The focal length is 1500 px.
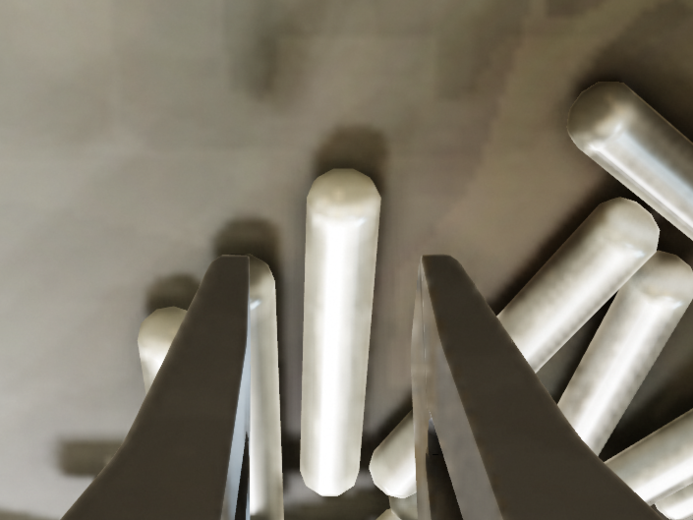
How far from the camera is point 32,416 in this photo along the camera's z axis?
184 mm

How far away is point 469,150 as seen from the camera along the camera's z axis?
0.15m

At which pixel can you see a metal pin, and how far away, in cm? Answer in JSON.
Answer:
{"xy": [331, 405], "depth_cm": 17.1}

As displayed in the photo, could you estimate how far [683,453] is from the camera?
0.581 ft

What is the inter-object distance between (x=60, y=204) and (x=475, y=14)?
48mm

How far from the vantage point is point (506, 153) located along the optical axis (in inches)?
5.91

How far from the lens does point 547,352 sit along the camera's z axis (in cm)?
16.4

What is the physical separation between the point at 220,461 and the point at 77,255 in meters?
0.06

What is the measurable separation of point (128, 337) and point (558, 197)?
0.171 ft

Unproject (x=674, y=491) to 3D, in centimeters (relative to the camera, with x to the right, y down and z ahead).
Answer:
(3.9, 2.8, 18.4)

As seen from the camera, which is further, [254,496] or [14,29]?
[254,496]

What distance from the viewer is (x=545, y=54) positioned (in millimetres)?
140

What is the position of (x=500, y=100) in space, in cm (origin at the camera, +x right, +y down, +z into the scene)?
(1.5, -1.5, 14.4)

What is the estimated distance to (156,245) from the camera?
15.9 cm

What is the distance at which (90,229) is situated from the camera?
15.7 centimetres

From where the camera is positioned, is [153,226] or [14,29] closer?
[14,29]

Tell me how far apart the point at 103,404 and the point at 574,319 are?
5.9 centimetres

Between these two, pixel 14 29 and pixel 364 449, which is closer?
pixel 14 29
